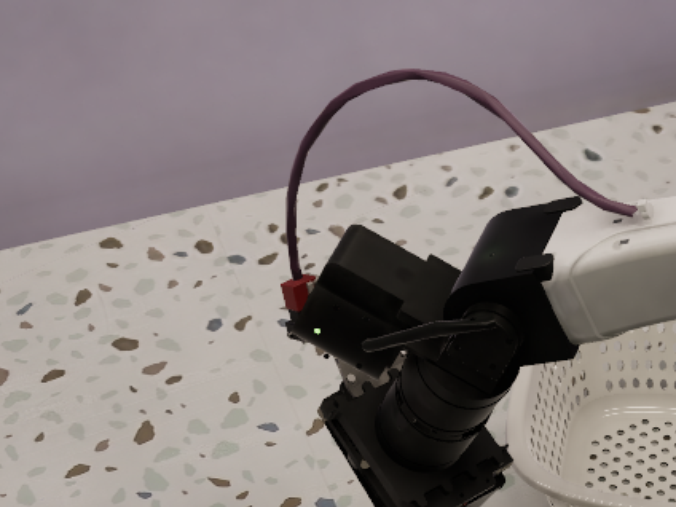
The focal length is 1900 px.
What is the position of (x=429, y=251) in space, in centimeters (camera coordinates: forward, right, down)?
(159.4, 7.7, -0.2)

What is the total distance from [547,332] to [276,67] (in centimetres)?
68.0

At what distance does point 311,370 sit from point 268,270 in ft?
0.423

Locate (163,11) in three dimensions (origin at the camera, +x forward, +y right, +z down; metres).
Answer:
(1.549, -0.138, -0.192)

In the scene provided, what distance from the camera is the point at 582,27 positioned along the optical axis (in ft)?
5.535

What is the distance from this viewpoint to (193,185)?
1.657 metres

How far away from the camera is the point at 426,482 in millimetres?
1120

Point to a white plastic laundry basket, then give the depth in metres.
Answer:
(555, 445), 1.362 metres

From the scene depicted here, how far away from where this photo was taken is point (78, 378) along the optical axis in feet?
4.894

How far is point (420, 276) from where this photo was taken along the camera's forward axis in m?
1.044

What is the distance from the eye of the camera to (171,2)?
1.546m

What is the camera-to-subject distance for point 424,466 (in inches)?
43.86

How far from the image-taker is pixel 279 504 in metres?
1.378
